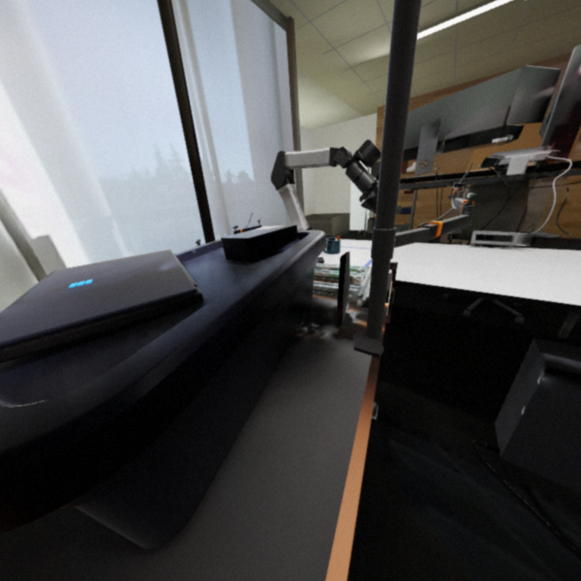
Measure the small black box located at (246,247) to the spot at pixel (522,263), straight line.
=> About 133.1cm.
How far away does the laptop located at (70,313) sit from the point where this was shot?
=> About 24.0cm.
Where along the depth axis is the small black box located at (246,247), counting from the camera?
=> About 43.3cm.
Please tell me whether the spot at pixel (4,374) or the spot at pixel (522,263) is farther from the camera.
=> The spot at pixel (522,263).
